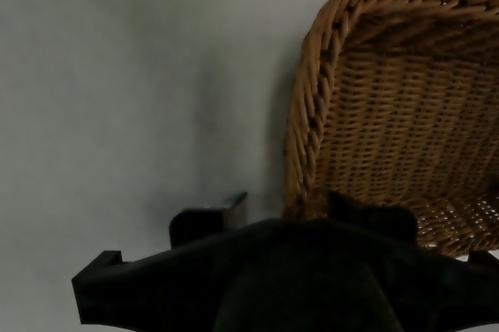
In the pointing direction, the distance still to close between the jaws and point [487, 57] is 4.9 centimetres.
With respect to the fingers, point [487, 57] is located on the right.
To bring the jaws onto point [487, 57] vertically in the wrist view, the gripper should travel 10.7 centimetres up.
